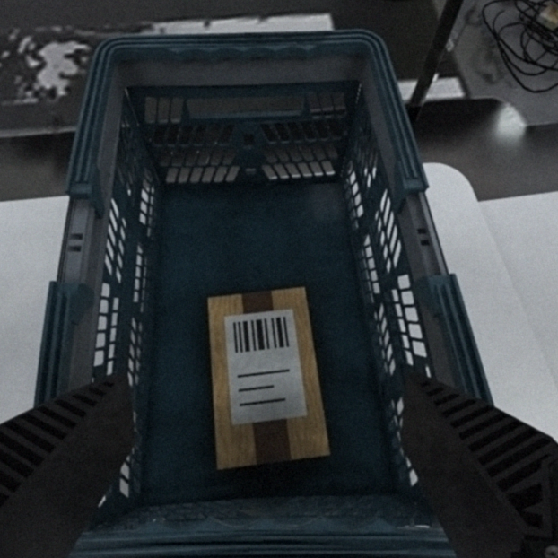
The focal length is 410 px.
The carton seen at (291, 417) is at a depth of 0.312 meters.
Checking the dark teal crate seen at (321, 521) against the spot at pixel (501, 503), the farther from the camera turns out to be the dark teal crate seen at (321, 521).
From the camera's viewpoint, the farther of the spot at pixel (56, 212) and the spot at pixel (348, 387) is the spot at pixel (56, 212).
